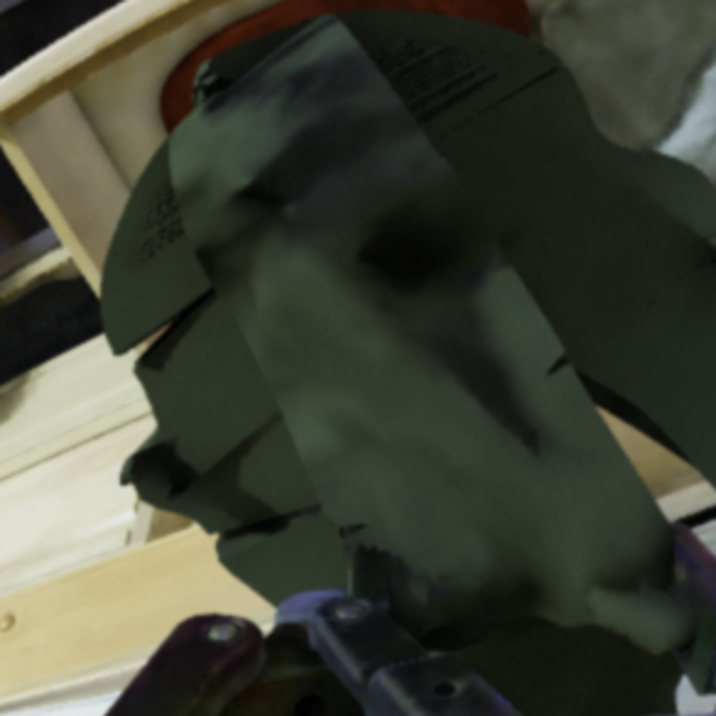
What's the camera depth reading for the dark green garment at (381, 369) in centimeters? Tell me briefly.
The dark green garment at (381, 369) sits about 15.2 centimetres away.
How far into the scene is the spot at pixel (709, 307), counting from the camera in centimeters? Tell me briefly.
It's roughly 27.5 centimetres from the lens.
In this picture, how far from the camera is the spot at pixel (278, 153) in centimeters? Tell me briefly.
It's roughly 17.5 centimetres from the lens.
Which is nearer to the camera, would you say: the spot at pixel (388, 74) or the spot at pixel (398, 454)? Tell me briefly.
The spot at pixel (398, 454).
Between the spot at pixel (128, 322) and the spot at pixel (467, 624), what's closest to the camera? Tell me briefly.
The spot at pixel (467, 624) is nearer the lens.
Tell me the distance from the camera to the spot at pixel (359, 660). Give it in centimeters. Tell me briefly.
Depth: 9.7 centimetres.
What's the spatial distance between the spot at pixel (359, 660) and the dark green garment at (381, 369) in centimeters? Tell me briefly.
Roughly 6.7 centimetres.
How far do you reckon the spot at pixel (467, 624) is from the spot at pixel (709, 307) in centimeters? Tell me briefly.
I'd say 19.2 centimetres.
